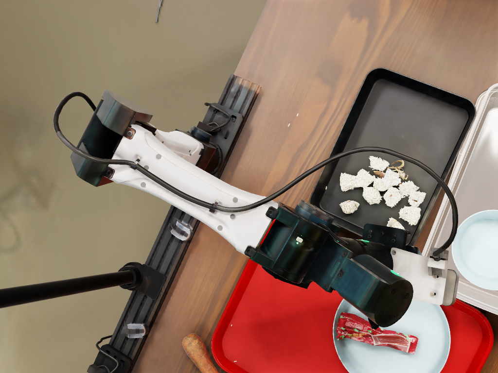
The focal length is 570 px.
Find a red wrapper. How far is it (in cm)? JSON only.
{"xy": [354, 327], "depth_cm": 95.1}
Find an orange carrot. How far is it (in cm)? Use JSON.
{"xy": [195, 345], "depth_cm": 102.3}
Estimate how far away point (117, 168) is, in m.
0.599
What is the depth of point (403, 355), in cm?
93.5
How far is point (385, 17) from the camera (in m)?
0.991
